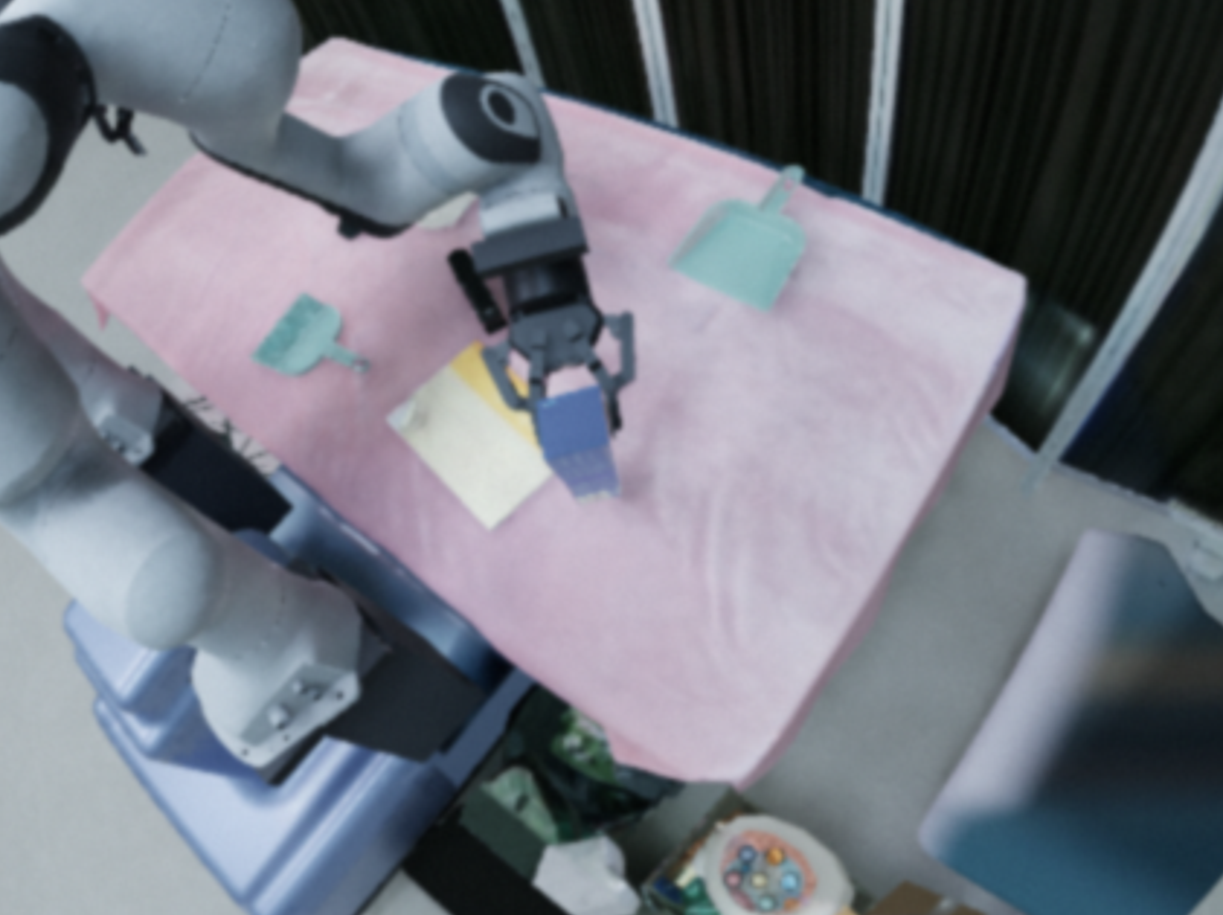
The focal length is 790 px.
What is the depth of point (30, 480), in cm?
42.3
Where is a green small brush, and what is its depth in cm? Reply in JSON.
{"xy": [321, 332], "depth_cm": 104.9}
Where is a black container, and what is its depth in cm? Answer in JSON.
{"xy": [524, 904], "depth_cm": 110.0}
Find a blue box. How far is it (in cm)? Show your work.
Location: (585, 437)
Edge pixels: (543, 455), (615, 438)
Apparent span = sqrt((615 - 543)^2 + (455 - 438)^2) = 74 px
True span ≈ 5.7 cm
Depth = focal length * true span / apparent span = 790 * 5.7 / 74 = 60.9 cm
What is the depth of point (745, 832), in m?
1.005
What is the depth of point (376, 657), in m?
0.795
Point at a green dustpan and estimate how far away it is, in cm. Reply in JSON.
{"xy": [721, 259], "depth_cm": 95.3}
